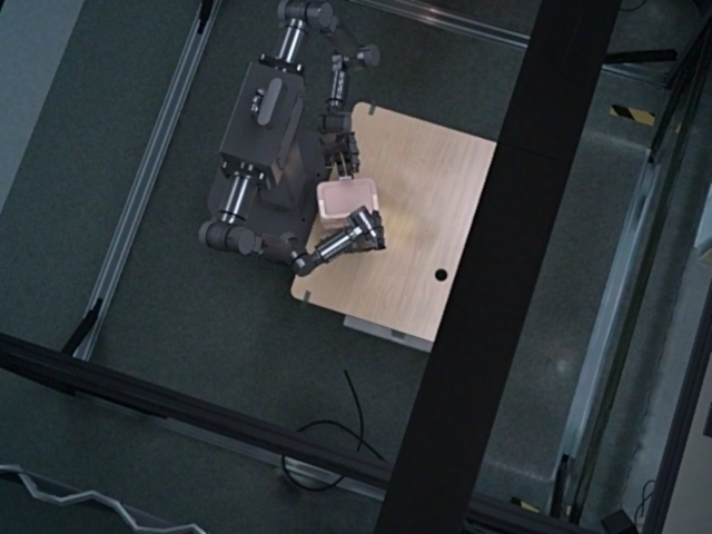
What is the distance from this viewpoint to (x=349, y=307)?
456.4 cm

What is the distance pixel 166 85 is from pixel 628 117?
1.979 metres

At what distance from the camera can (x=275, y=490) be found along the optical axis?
4999mm

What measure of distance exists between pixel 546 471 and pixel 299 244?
1.560 metres

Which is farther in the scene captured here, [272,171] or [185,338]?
[185,338]

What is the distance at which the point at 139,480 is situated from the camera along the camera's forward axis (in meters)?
5.019

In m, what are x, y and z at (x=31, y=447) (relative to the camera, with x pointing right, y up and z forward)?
(-1.318, -0.735, 5.055)

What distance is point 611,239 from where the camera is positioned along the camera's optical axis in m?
5.175

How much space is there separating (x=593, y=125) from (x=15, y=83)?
2492 mm

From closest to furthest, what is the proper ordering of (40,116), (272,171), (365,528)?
(272,171)
(365,528)
(40,116)

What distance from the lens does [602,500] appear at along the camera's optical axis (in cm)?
496.1

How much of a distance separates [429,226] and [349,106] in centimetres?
93.2

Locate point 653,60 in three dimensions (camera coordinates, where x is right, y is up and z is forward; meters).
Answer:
(1.216, 0.844, 5.083)

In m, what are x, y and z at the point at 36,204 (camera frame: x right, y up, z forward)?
(-1.354, 0.266, 5.263)

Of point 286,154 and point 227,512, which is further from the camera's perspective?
point 227,512

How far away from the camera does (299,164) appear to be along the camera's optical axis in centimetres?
455.1

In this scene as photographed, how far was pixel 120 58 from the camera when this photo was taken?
538.7 cm

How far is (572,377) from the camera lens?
5063mm

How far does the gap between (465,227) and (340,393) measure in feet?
3.051

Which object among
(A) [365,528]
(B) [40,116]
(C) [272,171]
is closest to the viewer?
(C) [272,171]

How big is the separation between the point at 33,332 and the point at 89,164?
74.9cm

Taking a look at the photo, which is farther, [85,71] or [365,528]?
[85,71]

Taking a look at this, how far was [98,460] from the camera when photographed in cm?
503.9
